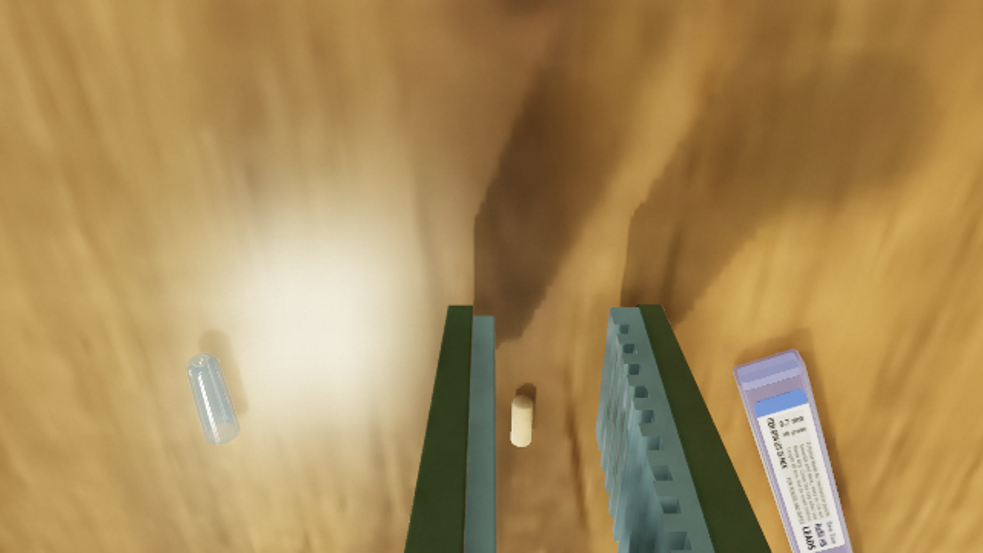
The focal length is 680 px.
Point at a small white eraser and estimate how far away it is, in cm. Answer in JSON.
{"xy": [526, 406], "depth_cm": 11.5}
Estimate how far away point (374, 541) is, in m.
0.14
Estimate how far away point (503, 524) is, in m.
0.14
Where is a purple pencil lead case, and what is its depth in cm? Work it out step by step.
Location: (800, 510)
Endpoints: (765, 468), (826, 448)
Span in the image = sqrt((826 - 765)^2 + (468 - 448)^2) = 64 px
Actual span ≈ 1.1 cm
Distance from the camera = focal length * actual span / span in the image = 680 * 1.1 / 64 = 11.7 cm
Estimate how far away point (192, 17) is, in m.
0.08
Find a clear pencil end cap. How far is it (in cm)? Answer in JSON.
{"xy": [208, 400], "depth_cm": 11.0}
